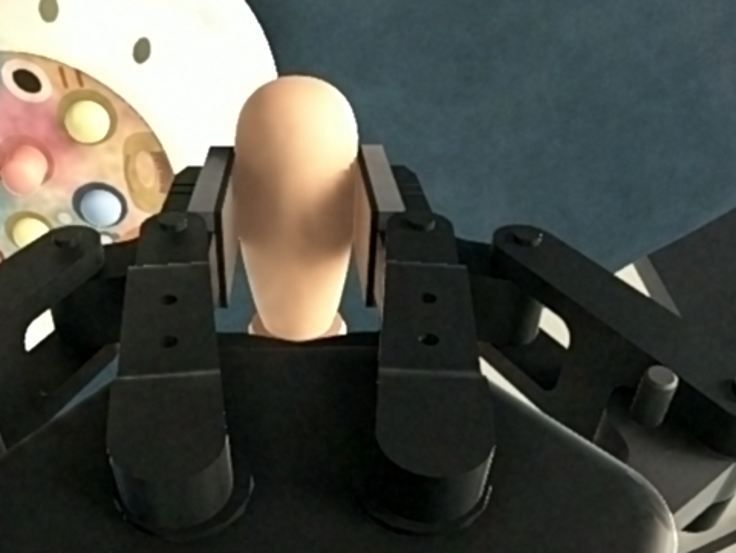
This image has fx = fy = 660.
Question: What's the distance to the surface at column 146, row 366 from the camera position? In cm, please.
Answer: Approximately 7.3 cm.

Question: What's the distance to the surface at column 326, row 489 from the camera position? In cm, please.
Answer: Approximately 6.8 cm.

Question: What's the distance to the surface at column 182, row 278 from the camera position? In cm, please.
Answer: Approximately 8.9 cm.

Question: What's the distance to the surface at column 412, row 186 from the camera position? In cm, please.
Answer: Approximately 14.2 cm.

